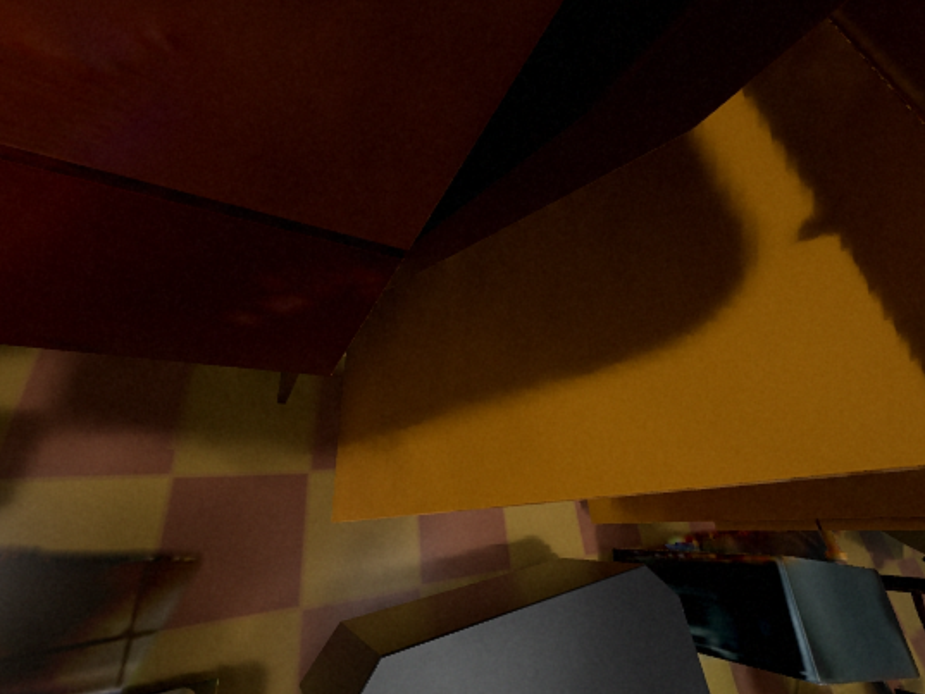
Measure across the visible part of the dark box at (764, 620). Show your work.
Real size ≈ 18.5 cm
Edge pixels: (757, 667), (774, 554)
Apparent size = √((774 − 757)² + (667 − 554)²) = 114 px
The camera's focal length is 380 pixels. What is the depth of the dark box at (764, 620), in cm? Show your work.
Depth = focal length × real size / apparent size = 380 × 18.5 / 114 = 61.7 cm
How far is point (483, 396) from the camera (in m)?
0.29
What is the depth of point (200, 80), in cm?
6.5
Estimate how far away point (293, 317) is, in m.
0.14
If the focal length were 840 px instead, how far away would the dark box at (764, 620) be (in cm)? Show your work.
Depth = focal length × real size / apparent size = 840 × 18.5 / 114 = 136.3 cm
